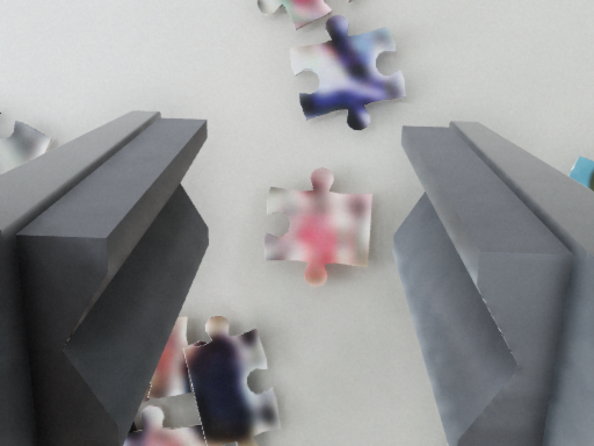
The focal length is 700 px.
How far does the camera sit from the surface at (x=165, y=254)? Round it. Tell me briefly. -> Close to 9 cm.
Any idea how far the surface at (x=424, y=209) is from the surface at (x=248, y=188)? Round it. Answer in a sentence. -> The distance is about 4 cm.
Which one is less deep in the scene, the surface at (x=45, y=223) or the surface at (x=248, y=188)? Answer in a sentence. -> The surface at (x=45, y=223) is in front.
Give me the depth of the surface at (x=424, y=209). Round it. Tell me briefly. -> Around 11 cm.
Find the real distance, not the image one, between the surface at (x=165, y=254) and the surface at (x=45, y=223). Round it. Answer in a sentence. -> The distance is about 3 cm.
